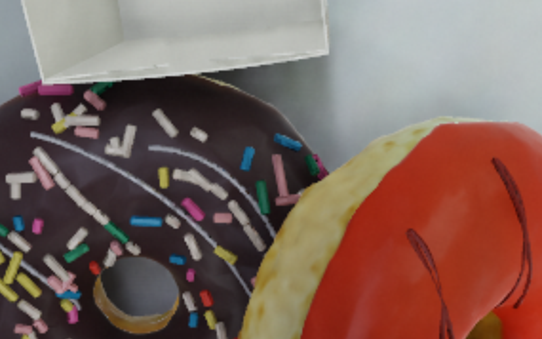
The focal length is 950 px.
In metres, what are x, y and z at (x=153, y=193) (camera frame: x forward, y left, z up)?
(0.191, 0.023, -0.005)

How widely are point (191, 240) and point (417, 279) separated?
0.172 ft

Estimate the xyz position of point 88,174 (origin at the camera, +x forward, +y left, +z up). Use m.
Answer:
(0.190, 0.036, -0.001)

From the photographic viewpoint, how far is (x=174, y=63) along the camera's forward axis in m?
0.181

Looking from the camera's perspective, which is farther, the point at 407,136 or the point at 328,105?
the point at 328,105

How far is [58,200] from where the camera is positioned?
0.627ft

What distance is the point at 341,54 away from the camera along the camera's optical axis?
0.224 m

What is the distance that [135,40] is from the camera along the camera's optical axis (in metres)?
0.223

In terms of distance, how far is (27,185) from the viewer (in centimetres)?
19.0

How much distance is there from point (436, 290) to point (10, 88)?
116 mm

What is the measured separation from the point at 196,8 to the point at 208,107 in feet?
0.124

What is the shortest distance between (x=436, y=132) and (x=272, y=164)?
36 millimetres

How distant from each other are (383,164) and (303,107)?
0.185ft

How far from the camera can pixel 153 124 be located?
7.51 inches

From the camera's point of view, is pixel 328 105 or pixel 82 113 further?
pixel 328 105

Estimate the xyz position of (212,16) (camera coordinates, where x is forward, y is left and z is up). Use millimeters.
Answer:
(223, 14, 35)

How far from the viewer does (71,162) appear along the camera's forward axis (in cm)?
19.0

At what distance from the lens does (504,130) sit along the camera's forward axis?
0.181 metres

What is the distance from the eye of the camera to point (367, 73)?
22.4 cm

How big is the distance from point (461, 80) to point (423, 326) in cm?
8.4
